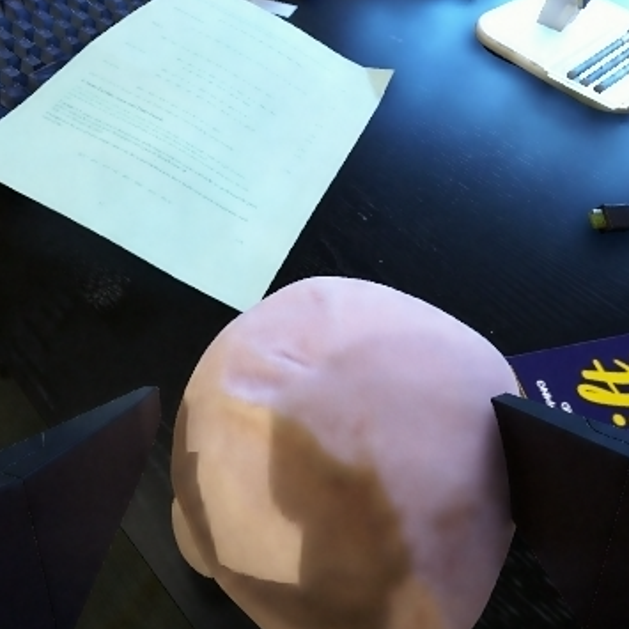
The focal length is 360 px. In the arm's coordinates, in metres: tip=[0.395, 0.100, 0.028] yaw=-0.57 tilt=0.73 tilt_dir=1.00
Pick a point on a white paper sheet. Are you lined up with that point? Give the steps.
White paper sheet: at (232, 124)
Where the gripper would land, going straight down: (298, 424)
Offset right in the image ≈ -0.039 m
Offset up in the image ≈ 0.236 m
Image right, in the arm's axes = (cos(yaw), sin(yaw)) = (cos(-0.57), sin(-0.57)) = (0.842, -0.540)
Image up, in the arm's axes = (-sin(yaw), cos(yaw)) = (0.540, 0.842)
Move = offset right × image right + offset up × image up = -0.039 × (0.842, -0.540) + 0.236 × (0.540, 0.842) = (0.095, 0.220) m
New position = tip + move = (0.395, 0.100) + (0.095, 0.220) = (0.490, 0.320) m
Distance to move = √(0.095² + 0.220²) = 0.240 m
Lined up (within 0.02 m)? 0.240 ≥ 0.02, so no
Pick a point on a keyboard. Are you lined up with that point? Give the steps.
Keyboard: at (36, 22)
Where the gripper would land, going straight down: (298, 424)
Offset right in the image ≈ -0.205 m
Offset up in the image ≈ 0.338 m
Image right, in the arm's axes = (cos(yaw), sin(yaw)) = (cos(-0.57), sin(-0.57)) = (0.842, -0.540)
Image up, in the arm's axes = (-sin(yaw), cos(yaw)) = (0.540, 0.842)
Move = offset right × image right + offset up × image up = -0.205 × (0.842, -0.540) + 0.338 × (0.540, 0.842) = (0.010, 0.395) m
New position = tip + move = (0.395, 0.100) + (0.010, 0.395) = (0.405, 0.495) m
Distance to move = √(0.010² + 0.395²) = 0.395 m
Lined up (within 0.02 m)? 0.395 ≥ 0.02, so no
